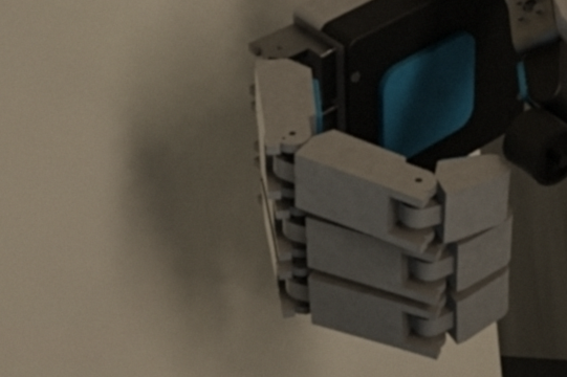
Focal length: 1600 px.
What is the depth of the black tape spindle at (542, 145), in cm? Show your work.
Real size ≈ 2.4 cm
Opposite edges: (524, 173), (559, 120)
Size in pixels = √((559 − 524)² + (173 − 120)²) = 64 px
Depth = focal length × real size ÷ size in pixels = 1600 × 2.4 ÷ 64 = 60.0 cm
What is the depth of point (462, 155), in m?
0.766
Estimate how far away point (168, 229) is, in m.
0.783
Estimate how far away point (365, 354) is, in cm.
83.6
